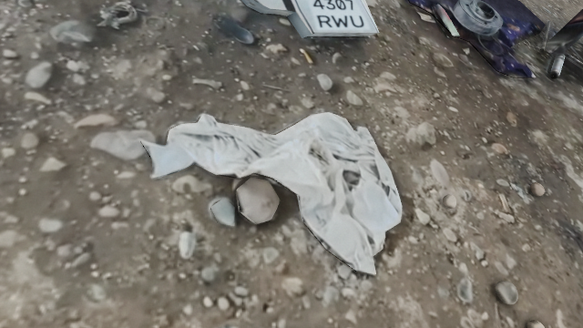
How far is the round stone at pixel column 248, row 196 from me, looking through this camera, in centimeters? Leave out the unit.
42.7

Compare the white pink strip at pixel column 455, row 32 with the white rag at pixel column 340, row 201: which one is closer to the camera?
white rag

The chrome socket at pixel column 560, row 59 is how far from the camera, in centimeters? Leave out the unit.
91.9

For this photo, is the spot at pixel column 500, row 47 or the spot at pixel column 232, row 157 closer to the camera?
spot at pixel column 232, row 157

